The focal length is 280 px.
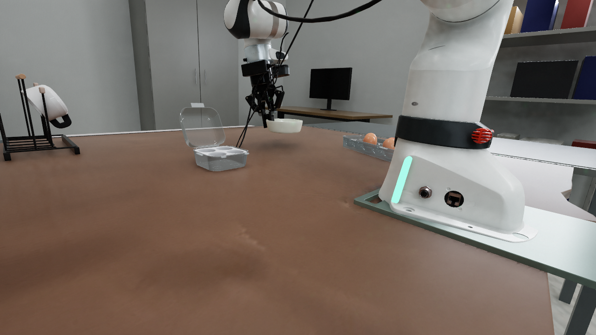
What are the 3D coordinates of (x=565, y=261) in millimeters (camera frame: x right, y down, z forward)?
(287, 101, 297)

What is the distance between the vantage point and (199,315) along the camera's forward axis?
0.699 feet

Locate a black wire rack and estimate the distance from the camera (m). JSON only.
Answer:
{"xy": [7, 158], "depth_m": 0.592}

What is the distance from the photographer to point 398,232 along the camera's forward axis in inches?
14.22

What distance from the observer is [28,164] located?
1.906 feet

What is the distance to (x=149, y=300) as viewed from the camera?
0.226 metres

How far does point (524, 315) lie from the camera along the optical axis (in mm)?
230

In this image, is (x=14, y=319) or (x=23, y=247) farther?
(x=23, y=247)

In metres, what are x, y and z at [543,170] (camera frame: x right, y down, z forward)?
(0.674, 0.007, 0.760)

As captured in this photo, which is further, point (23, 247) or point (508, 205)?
point (508, 205)

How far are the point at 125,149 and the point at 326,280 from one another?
727 mm

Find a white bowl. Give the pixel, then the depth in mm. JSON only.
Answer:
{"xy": [285, 127], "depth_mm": 852}

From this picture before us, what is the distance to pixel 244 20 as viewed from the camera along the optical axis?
71.0cm

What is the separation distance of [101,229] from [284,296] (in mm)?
247

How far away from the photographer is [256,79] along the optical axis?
2.831ft

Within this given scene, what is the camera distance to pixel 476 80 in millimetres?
370

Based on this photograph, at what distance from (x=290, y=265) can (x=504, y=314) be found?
0.614ft

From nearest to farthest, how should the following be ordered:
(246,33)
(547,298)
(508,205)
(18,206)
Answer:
(547,298)
(508,205)
(18,206)
(246,33)

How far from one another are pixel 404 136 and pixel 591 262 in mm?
248
